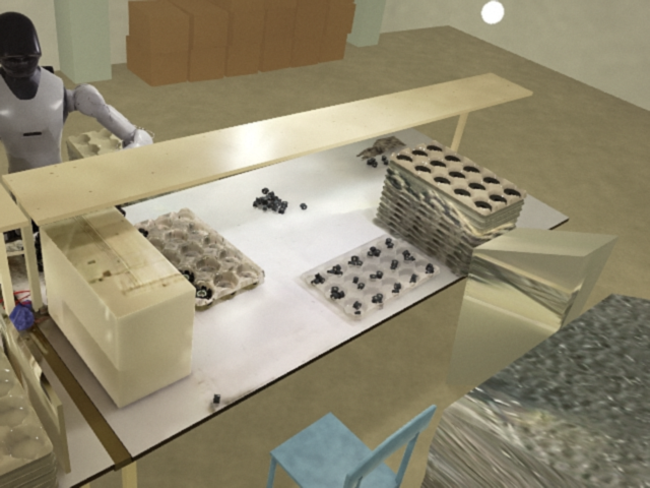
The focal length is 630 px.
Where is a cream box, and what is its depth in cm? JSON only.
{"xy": [82, 265], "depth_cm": 201.7}
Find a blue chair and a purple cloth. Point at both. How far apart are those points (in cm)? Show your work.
Blue chair: at (316, 459), depth ≈ 237.4 cm
Purple cloth: at (20, 316), depth ≈ 230.3 cm
Difference in the image plane ≈ 120.4 cm
Depth difference = 237.4 - 230.3 = 7.1 cm
Total distance = √(difference in the image plane² + depth difference²) = √(120.4² + 7.1²) = 120.6 cm
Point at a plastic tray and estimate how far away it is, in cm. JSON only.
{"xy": [188, 249], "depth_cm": 276.7}
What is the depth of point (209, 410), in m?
2.133
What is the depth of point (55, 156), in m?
2.764
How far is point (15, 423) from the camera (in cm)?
179.1
